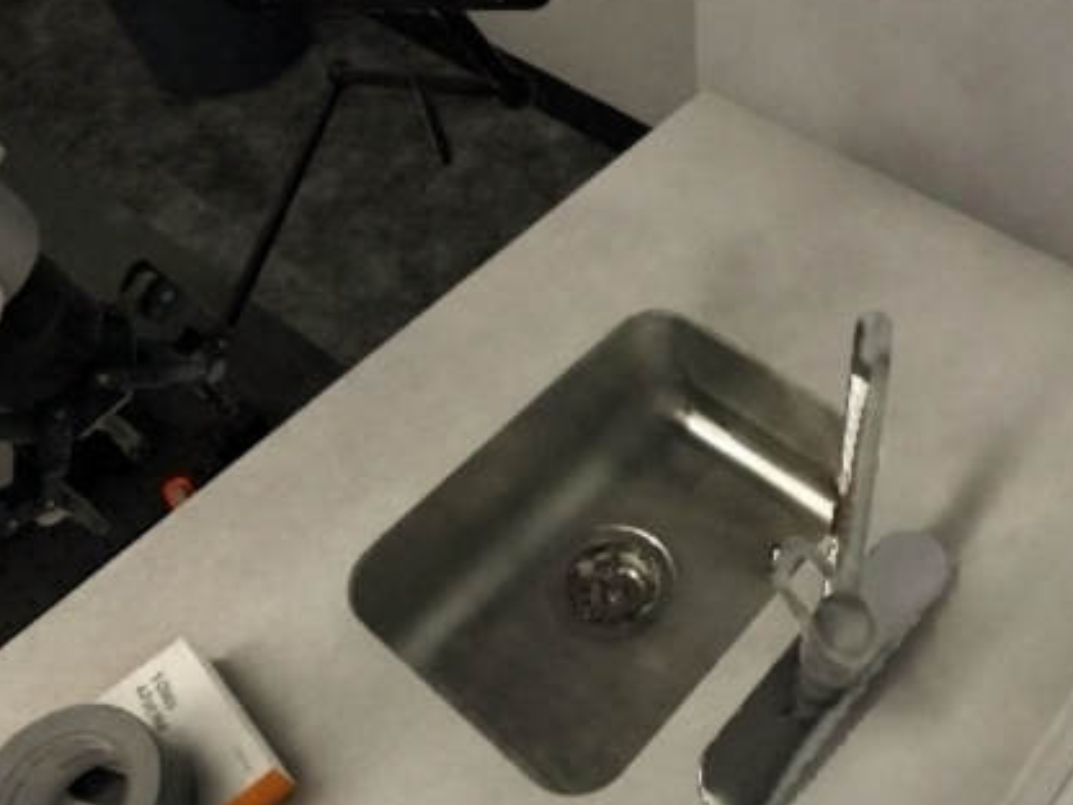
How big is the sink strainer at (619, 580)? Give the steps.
Physical size ≈ 7.8 cm
Edge pixels: (584, 616), (643, 557)
Size in the image = √((643 − 584)² + (616 − 557)²) = 83 px
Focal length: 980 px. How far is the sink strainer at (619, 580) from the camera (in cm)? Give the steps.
Distance = focal length × physical size ÷ size in the image = 980 × 7.8 ÷ 83 = 92.1 cm
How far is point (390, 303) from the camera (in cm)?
208.8
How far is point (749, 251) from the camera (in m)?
0.914
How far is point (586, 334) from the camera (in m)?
0.869
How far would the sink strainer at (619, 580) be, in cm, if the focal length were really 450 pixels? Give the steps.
Distance = focal length × physical size ÷ size in the image = 450 × 7.8 ÷ 83 = 42.3 cm
